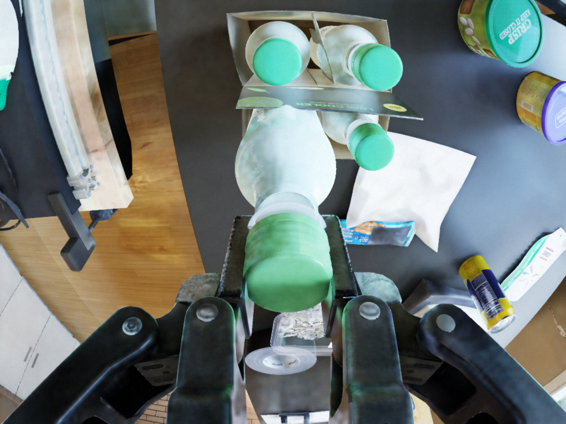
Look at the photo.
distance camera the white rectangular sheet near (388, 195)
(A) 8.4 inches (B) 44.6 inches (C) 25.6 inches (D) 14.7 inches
D

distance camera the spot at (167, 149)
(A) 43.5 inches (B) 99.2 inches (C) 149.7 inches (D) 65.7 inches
A

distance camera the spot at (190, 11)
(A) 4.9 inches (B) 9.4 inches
B

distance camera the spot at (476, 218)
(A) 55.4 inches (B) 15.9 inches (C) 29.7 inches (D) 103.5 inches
B

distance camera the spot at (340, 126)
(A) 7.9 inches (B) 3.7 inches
A

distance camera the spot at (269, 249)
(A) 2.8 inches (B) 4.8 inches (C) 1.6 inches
A

